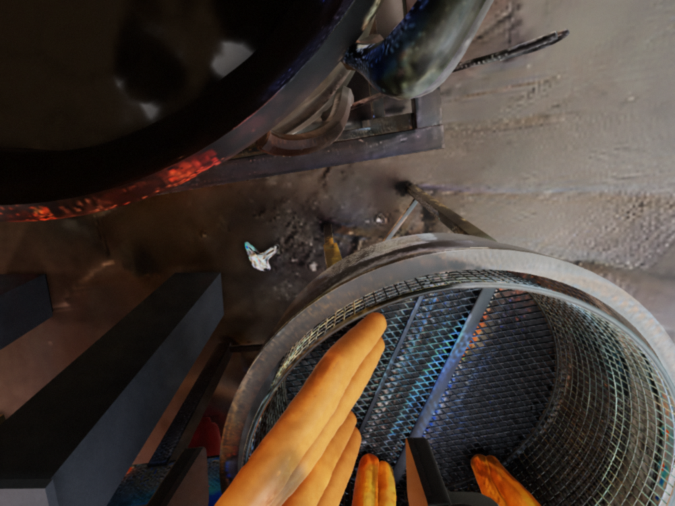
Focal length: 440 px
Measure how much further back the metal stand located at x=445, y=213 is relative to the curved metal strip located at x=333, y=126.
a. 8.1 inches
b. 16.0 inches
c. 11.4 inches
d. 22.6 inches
c. 11.4 inches
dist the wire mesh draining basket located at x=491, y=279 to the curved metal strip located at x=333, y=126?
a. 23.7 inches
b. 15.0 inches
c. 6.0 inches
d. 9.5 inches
d. 9.5 inches
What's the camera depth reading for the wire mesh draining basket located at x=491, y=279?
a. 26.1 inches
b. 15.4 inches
b. 15.4 inches
